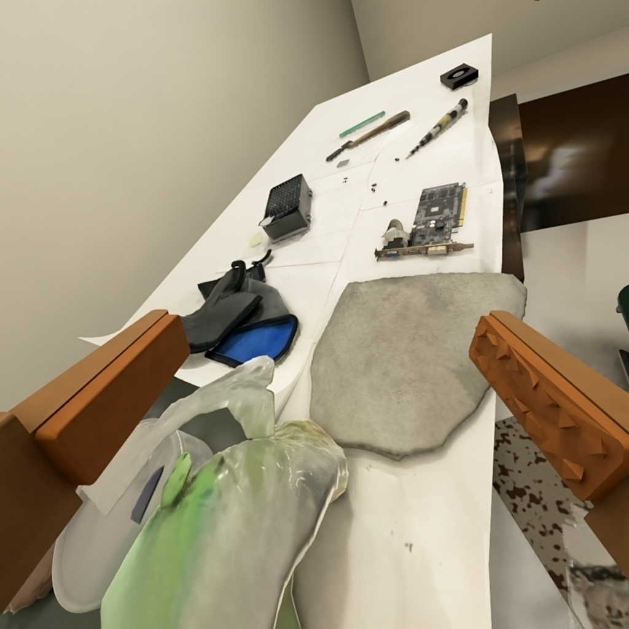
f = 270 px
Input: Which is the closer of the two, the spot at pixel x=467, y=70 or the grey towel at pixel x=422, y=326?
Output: It looks like the grey towel at pixel x=422, y=326 is nearer.
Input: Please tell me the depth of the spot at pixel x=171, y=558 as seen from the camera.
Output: I'd say 18.2 centimetres.
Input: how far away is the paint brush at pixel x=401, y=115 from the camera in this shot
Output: About 64.1 centimetres.
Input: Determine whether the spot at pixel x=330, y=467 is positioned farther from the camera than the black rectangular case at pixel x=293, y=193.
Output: No.
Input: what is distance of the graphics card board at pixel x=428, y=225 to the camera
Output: Estimated at 39.6 centimetres.
